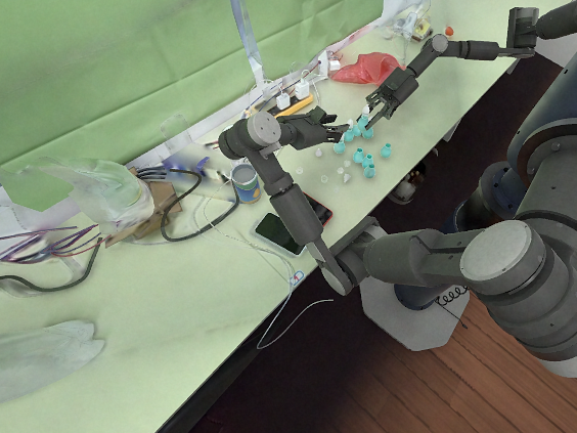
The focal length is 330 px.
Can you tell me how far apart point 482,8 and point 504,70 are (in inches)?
18.52

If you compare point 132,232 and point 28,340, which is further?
point 132,232

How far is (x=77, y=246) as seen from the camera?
988mm

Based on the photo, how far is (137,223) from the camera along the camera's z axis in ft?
3.142

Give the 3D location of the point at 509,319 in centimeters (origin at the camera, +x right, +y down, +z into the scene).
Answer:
(23.5, 11.0, 31.5)

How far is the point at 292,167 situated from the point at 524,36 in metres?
0.861

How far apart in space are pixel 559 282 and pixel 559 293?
11 mm

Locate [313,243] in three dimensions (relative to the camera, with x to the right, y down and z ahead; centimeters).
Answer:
(5.6, 4.5, 62.0)

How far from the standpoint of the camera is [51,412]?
0.836m

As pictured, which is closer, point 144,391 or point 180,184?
point 144,391

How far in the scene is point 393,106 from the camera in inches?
35.19

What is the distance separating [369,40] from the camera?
4.275 ft

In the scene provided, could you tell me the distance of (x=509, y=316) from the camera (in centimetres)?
31.1

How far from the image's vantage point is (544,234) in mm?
319

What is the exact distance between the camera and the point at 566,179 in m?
0.341

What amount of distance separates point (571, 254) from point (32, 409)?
1003 millimetres

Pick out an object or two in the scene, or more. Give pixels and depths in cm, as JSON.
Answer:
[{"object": "open cardboard box", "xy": [161, 202], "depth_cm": 97.3}]

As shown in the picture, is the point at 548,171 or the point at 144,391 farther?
the point at 144,391
